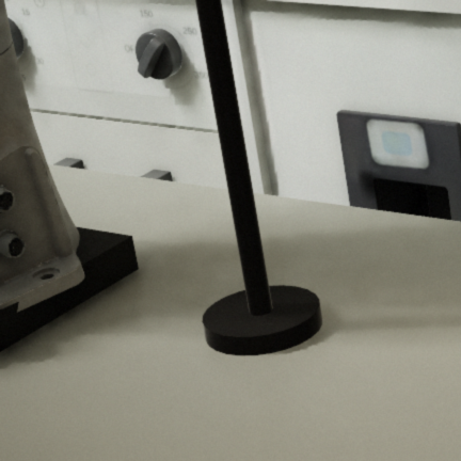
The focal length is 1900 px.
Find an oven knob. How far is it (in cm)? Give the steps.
Location: (153, 52)
Edges: (159, 29), (159, 80)
Apparent size = 80 - 29 = 51 px
Physical size: about 4.0 cm
Depth = focal length * physical size / apparent size = 1900 * 4.0 / 51 = 149.0 cm
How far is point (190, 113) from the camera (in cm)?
151.0
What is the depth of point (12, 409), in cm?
106.6
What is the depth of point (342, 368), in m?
1.061
